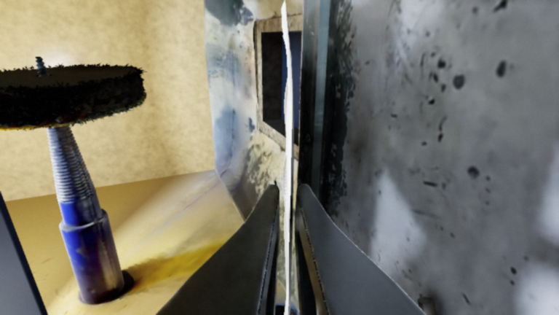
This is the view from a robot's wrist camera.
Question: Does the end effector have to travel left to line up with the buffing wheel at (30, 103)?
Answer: Yes

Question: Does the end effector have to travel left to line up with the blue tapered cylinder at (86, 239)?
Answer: Yes

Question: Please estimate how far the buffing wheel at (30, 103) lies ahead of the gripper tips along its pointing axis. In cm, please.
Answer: 5.2 cm

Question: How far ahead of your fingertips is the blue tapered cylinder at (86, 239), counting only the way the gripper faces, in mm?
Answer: 60 mm

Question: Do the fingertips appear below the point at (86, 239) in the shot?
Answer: No

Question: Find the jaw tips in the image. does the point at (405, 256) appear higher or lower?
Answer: Lower

